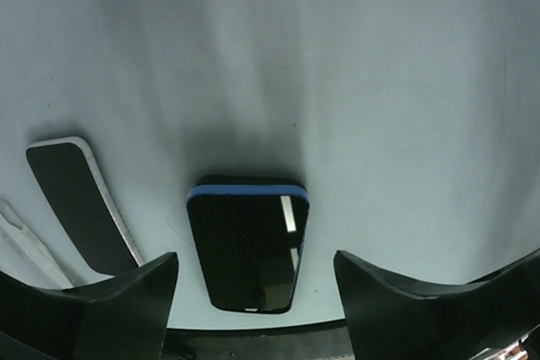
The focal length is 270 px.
How far ahead along the tool axis is the black phone seen at [225, 233] from the TCP (millimeters)?
About 23 millimeters along the axis.
Along the gripper's pointing direction, how far is the fingertip plane from the clear phone case seen at [0, 224] (millimeters)?
Estimated 52 millimeters.
How much lateral travel brings the tool tip in line with the clear phone case seen at [0, 224] (millimeters)?
314 millimeters left to line up with the clear phone case seen at [0, 224].
is the gripper right of the black phone seen at [225, 233]
Yes.
What's the approach distance from the fingertips to the point at [175, 331] (millimeters)?
28 millimeters along the approach axis.
The point at [263, 196] within 20 millimeters of the fingers' ends?
No.
